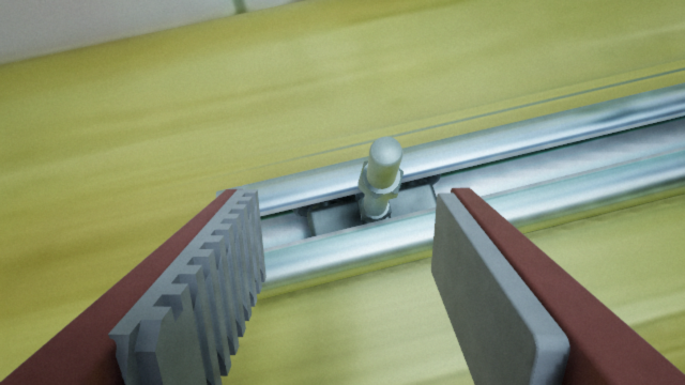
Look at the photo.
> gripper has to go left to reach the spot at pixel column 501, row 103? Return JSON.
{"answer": false}
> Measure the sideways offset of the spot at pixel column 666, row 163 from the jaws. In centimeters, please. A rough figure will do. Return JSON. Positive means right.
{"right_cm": 15}
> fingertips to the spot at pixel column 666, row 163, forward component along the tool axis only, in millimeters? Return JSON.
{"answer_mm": 102}
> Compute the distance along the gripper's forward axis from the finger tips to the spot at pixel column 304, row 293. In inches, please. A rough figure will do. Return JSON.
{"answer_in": 4}
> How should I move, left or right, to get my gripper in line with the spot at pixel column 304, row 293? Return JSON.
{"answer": "left"}
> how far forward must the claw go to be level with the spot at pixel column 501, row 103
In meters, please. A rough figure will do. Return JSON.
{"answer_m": 0.17}
